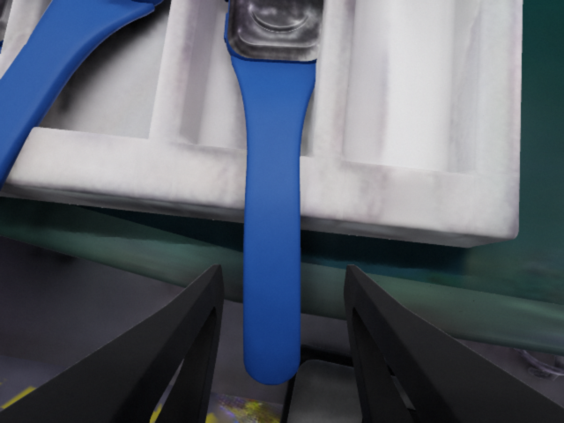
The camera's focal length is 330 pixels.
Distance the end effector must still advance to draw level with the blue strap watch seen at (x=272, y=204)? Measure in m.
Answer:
0.006 m
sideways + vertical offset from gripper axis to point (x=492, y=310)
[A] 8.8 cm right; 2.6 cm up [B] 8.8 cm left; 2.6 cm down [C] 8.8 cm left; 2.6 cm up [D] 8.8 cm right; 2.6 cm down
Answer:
D
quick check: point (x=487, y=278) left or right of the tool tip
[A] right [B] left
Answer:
A
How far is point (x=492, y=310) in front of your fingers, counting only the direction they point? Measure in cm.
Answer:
0.8 cm
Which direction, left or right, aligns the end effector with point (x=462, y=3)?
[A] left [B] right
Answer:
B
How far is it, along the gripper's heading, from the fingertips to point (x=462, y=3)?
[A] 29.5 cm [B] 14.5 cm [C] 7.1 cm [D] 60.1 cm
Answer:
C
